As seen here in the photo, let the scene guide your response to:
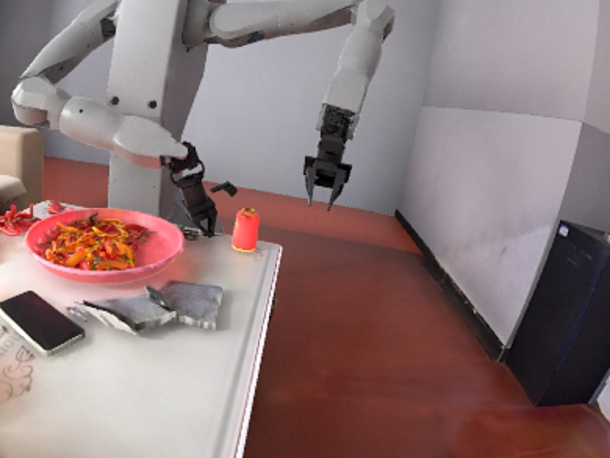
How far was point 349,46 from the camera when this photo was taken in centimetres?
93.1

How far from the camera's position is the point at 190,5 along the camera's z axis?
0.94 meters

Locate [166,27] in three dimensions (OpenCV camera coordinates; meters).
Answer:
(-0.370, -0.546, 0.901)

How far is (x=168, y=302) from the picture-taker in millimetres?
635

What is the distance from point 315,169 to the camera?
79.4cm

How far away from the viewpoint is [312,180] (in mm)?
792

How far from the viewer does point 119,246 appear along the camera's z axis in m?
0.76

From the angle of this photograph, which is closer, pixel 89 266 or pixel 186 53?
pixel 89 266

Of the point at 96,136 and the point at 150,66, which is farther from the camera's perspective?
the point at 150,66

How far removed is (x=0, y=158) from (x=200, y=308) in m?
1.47

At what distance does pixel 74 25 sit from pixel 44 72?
0.19 m

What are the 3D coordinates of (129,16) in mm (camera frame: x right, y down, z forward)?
(-484, -593, 885)

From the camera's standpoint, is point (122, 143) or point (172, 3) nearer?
point (122, 143)

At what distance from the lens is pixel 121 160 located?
42.30 inches

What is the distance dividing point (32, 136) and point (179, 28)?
3.390 ft

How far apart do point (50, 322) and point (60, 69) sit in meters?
0.74

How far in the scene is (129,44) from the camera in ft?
2.99
